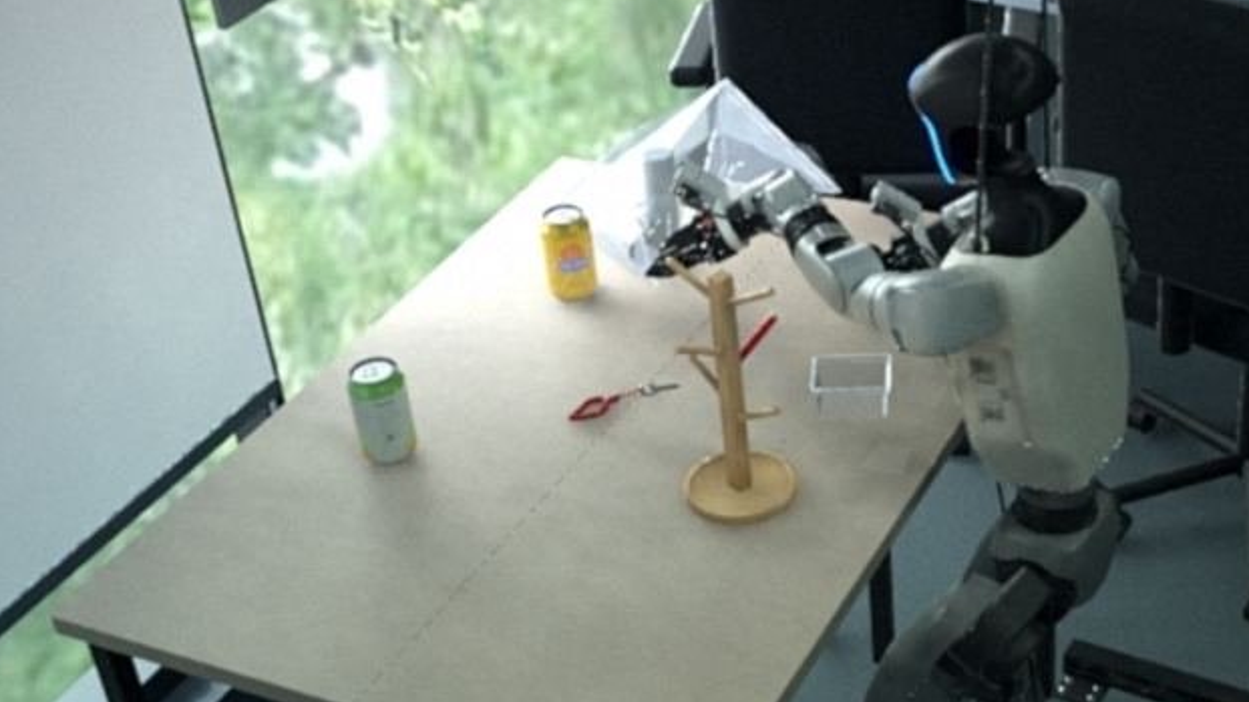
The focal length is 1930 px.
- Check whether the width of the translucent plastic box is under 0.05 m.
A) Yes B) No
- B
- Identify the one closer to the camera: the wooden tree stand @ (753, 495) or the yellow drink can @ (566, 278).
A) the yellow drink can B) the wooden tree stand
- B
